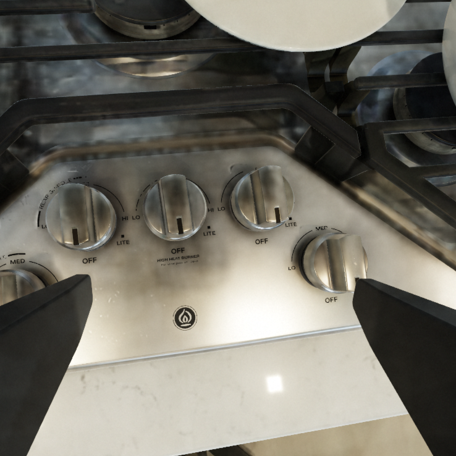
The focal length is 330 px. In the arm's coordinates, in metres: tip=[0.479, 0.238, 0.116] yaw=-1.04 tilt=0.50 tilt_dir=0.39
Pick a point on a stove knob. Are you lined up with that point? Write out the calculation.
Stove knob: at (185, 213)
Going straight down, the gripper lands at: (195, 287)
Gap right in the picture ≈ -0.010 m
Gap up in the picture ≈ 0.045 m
Picture right, in the arm's axes = (cos(yaw), sin(yaw)) = (cos(-1.04), sin(-1.04)) = (0.506, -0.862)
Picture up, in the arm's axes = (-sin(yaw), cos(yaw)) = (0.862, 0.506)
Move = gap right × picture right + gap up × picture up = -0.010 × (0.506, -0.862) + 0.045 × (0.862, 0.506) = (0.034, 0.031) m
Target = tip + move = (0.479, 0.238) + (0.034, 0.031) = (0.513, 0.269) m
Length of the move = √(0.034² + 0.031²) = 0.046 m
Lined up (within 0.02 m)? 0.046 ≥ 0.02, so no
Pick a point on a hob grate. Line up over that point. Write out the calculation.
Hob grate: at (374, 139)
Going straight down, the gripper lands at: (195, 287)
Gap right in the picture ≈ 0.120 m
Gap up in the picture ≈ 0.104 m
Picture right, in the arm's axes = (cos(yaw), sin(yaw)) = (cos(-1.04), sin(-1.04)) = (0.506, -0.862)
Picture up, in the arm's axes = (-sin(yaw), cos(yaw)) = (0.862, 0.506)
Move = gap right × picture right + gap up × picture up = 0.120 × (0.506, -0.862) + 0.104 × (0.862, 0.506) = (0.150, -0.051) m
Target = tip + move = (0.479, 0.238) + (0.150, -0.051) = (0.629, 0.187) m
Length of the move = √(0.150² + (-0.051)²) = 0.158 m
Lined up before the move (within 0.02 m)? 0.158 ≥ 0.02, so no
